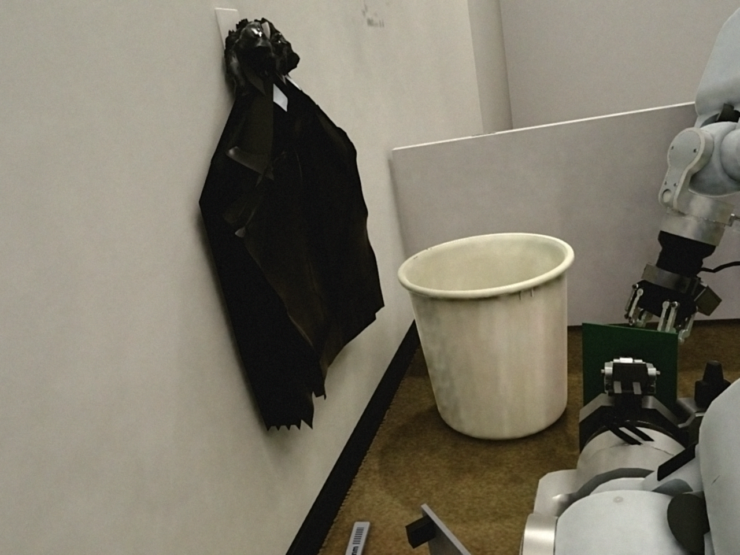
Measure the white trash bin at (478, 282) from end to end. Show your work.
True size ~ 34.1 cm
Edge pixels: (485, 234), (485, 439)
Apparent size = 439 - 234 = 205 px
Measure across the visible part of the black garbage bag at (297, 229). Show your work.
True size ~ 32.9 cm
Edge pixels: (268, 77), (326, 377)
Apparent size = sqrt((326 - 268)**2 + (377 - 77)**2) = 306 px
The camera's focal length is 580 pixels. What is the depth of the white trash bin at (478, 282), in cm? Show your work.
Depth = focal length * true size / apparent size = 580 * 34.1 / 205 = 96.5 cm
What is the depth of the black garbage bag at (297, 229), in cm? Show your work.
Depth = focal length * true size / apparent size = 580 * 32.9 / 306 = 62.4 cm
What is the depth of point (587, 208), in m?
1.066
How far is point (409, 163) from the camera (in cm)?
113.1
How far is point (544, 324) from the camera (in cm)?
80.6
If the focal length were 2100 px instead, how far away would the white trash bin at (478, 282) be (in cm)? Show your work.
Depth = focal length * true size / apparent size = 2100 * 34.1 / 205 = 349.3 cm
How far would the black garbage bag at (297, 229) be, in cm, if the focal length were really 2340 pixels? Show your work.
Depth = focal length * true size / apparent size = 2340 * 32.9 / 306 = 251.6 cm
